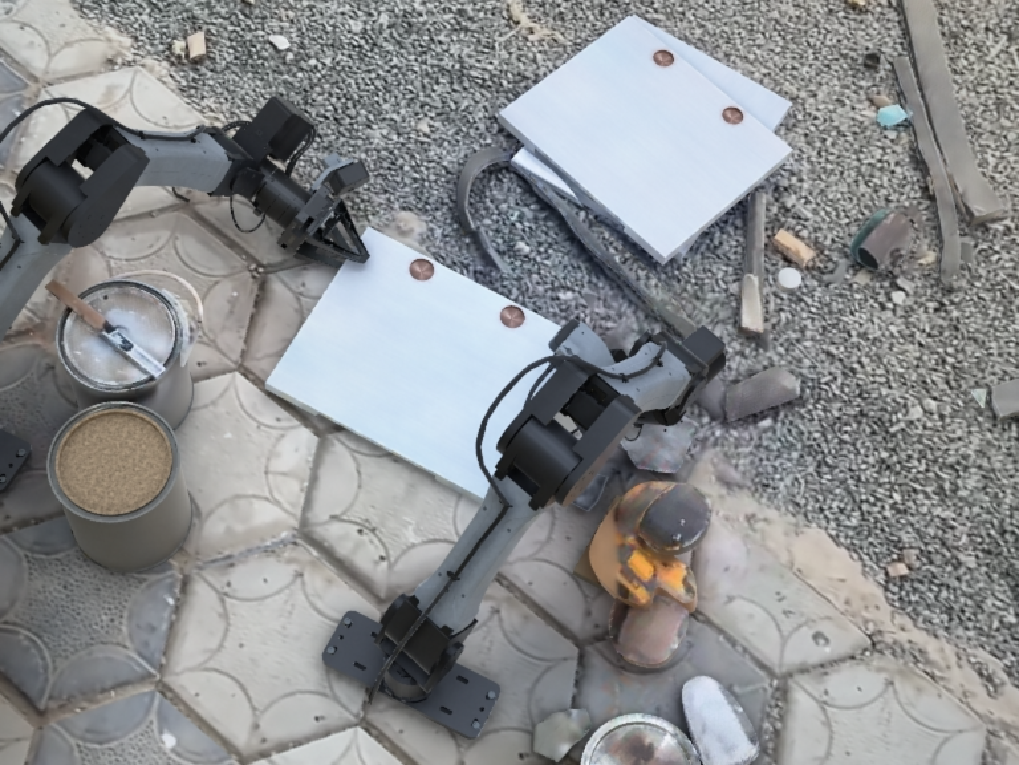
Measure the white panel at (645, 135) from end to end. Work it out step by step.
True size ≈ 30.7 cm
Edge pixels: (563, 64), (729, 208)
Size in the image = √((729 − 563)² + (208 − 64)²) = 220 px
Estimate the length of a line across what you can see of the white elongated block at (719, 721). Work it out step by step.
True size ≈ 6.7 cm
Edge pixels: (688, 731), (744, 713)
Size in the image = √((744 − 688)² + (731 − 713)²) = 59 px
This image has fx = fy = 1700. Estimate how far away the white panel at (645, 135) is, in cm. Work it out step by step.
Depth = focal length × true size / size in the image = 1700 × 30.7 / 220 = 237.2 cm
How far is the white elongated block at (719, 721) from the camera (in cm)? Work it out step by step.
Depth = focal length × true size / size in the image = 1700 × 6.7 / 59 = 193.1 cm
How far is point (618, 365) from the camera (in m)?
1.76
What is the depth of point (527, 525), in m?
1.74
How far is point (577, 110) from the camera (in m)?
2.26
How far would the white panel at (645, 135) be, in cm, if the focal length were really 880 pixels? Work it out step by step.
Depth = focal length × true size / size in the image = 880 × 30.7 / 220 = 122.8 cm
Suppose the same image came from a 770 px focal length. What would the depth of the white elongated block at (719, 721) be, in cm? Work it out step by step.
Depth = focal length × true size / size in the image = 770 × 6.7 / 59 = 87.4 cm
